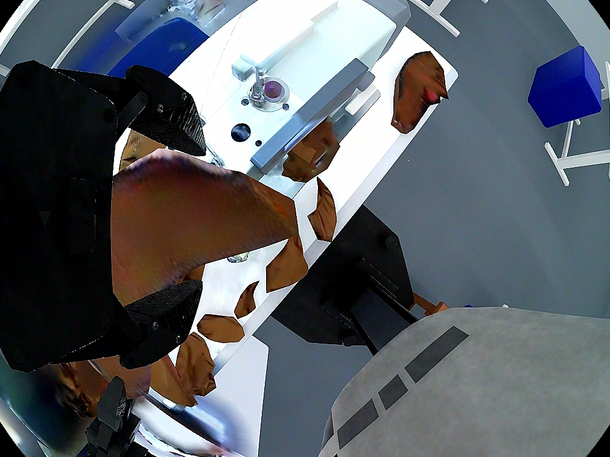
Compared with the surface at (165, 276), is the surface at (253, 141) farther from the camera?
Yes
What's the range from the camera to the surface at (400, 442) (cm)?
10.4 cm
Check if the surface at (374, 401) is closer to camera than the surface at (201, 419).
Yes
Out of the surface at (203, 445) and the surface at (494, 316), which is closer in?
The surface at (494, 316)
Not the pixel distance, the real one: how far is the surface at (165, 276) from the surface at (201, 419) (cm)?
64.9 cm
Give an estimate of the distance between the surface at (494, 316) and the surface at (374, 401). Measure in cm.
11.3 cm
